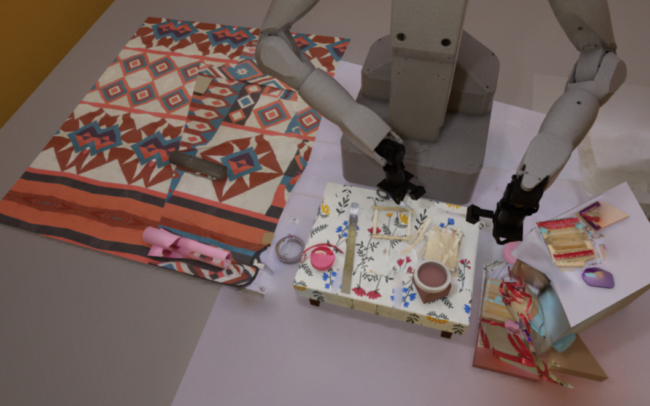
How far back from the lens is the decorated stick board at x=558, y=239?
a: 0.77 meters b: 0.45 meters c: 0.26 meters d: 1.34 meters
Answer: d
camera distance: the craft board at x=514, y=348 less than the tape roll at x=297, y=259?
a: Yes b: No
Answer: a
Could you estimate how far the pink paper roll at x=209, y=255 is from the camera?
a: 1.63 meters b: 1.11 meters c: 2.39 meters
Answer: a
